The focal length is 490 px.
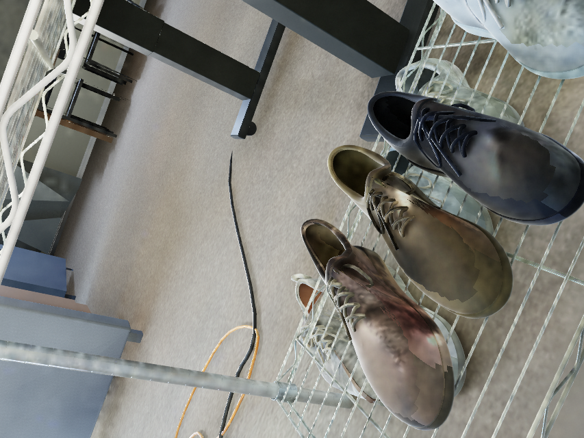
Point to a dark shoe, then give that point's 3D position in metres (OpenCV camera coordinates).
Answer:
[541, 168], at (0.215, -0.043, 0.415)

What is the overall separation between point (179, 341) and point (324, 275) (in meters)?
1.162

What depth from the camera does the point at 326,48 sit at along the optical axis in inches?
36.27

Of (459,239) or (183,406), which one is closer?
(459,239)

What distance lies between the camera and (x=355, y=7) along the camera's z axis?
865 mm

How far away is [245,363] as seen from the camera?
1197mm

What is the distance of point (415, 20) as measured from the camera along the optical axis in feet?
3.013

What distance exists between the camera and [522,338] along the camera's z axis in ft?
1.968

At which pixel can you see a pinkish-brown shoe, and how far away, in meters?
(414, 353), 0.480 meters

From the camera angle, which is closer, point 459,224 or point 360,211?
point 459,224

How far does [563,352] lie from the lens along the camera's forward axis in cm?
55.2

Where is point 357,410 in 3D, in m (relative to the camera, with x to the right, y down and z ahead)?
(0.109, 0.320, 0.814)

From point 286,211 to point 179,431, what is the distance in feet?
2.358

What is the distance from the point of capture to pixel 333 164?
25.07 inches

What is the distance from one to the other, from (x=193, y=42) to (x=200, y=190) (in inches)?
25.17

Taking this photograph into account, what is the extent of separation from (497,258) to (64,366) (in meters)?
0.523

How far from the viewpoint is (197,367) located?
4.725 ft

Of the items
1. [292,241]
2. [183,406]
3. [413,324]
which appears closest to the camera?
[413,324]

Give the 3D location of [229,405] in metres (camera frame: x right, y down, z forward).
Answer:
(-0.151, 0.453, 1.195)
